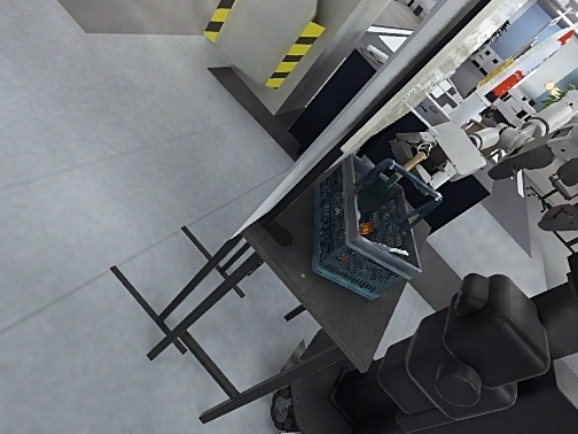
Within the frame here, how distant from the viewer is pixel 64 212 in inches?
57.93

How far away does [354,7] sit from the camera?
7.617ft

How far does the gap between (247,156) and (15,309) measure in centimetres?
152.7

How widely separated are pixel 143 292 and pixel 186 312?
0.193 m

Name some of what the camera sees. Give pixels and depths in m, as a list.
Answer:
- basket (328, 261): 0.818 m
- glue tube (499, 85): 0.549 m

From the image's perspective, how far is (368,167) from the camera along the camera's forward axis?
0.974 meters

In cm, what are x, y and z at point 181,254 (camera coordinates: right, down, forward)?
(-49.6, 17.2, 168.5)

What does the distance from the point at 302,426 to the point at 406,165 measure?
38.06 inches

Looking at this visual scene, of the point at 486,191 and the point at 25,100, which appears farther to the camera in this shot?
the point at 486,191

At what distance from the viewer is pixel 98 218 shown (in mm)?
1542

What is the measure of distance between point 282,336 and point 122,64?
1.827 m

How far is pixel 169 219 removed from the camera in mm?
1752

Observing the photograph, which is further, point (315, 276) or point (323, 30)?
point (323, 30)

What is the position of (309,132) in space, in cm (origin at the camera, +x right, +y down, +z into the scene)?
(14.0, -58.7, 253.9)

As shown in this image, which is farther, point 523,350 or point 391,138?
point 391,138

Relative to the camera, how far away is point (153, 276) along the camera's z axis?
1542 mm

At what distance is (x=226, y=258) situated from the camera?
182.4 centimetres

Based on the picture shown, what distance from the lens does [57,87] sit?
180.5 centimetres
